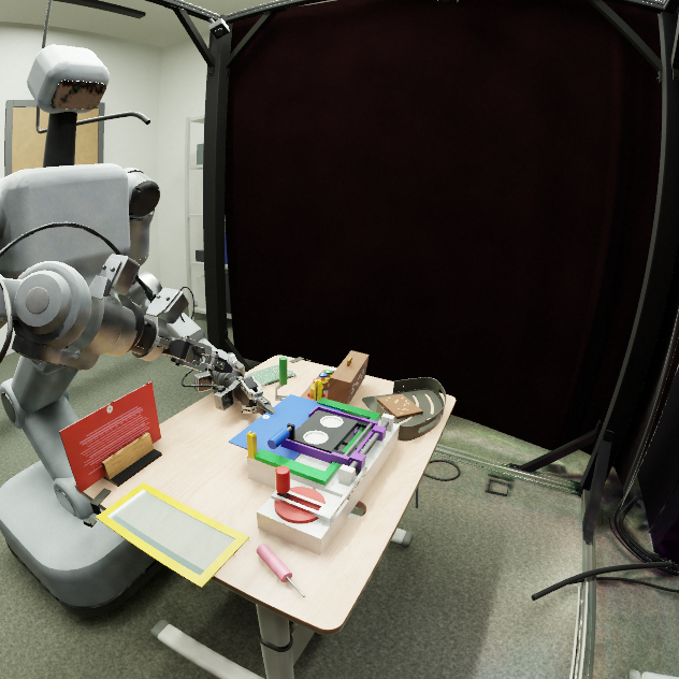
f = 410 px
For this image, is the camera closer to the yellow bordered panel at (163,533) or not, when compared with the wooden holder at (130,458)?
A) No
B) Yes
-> B
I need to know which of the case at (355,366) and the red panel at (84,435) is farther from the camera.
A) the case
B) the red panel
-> A
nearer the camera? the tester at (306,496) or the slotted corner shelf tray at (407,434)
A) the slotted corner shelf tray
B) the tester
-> B
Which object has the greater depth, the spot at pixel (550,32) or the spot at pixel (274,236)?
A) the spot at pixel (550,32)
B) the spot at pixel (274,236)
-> B
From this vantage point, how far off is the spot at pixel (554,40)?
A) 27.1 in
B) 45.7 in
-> B
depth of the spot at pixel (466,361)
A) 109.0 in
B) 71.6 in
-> B
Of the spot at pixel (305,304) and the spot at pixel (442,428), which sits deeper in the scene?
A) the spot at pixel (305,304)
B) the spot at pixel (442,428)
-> A
